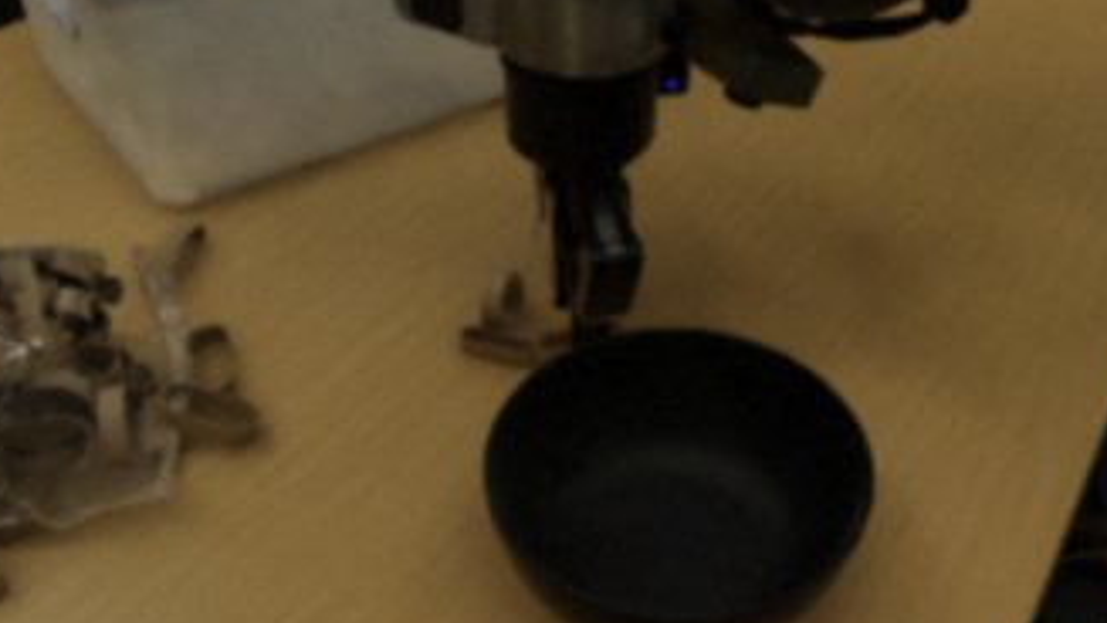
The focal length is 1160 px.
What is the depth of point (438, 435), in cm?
60.5
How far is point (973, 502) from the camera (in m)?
0.577
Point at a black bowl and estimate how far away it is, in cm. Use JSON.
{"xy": [739, 472], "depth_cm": 57.9}
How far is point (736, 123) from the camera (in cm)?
88.1
